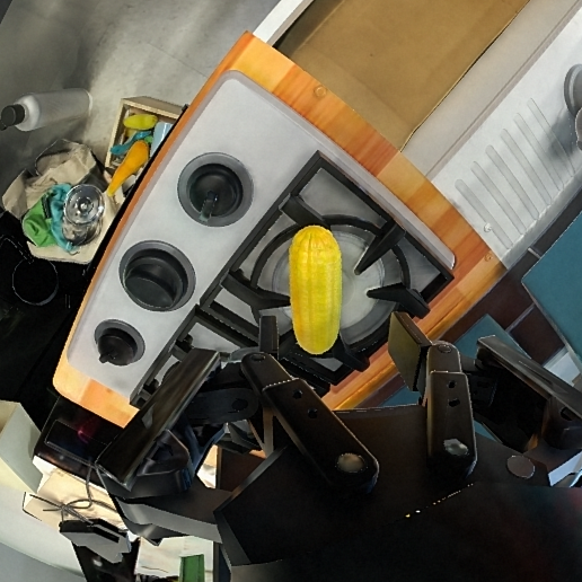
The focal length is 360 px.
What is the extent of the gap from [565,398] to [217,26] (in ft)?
2.653

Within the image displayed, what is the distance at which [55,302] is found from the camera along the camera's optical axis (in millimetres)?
792

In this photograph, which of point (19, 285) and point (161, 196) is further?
point (19, 285)

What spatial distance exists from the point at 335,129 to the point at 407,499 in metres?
0.211

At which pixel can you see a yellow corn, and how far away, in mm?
(314, 241), 192 mm

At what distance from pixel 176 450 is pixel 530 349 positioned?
252 millimetres

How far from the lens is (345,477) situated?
6.5 centimetres

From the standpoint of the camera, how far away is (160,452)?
7.6 cm

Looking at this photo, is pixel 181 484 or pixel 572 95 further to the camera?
pixel 572 95

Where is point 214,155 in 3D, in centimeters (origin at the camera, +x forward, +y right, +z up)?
(20.4, -4.6, 8.3)

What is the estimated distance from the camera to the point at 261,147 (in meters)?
0.206

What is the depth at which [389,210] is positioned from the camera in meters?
0.231

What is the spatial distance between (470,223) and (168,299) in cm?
23.3

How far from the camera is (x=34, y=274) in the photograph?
70.7 centimetres

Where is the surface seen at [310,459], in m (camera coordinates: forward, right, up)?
(0.074, 0.005, -0.038)

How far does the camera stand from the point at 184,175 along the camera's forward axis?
209 mm

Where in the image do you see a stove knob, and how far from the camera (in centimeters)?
[161, 273], 23.1 centimeters

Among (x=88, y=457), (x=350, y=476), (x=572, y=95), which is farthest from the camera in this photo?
(x=88, y=457)

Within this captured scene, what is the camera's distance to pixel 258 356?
11.9 cm
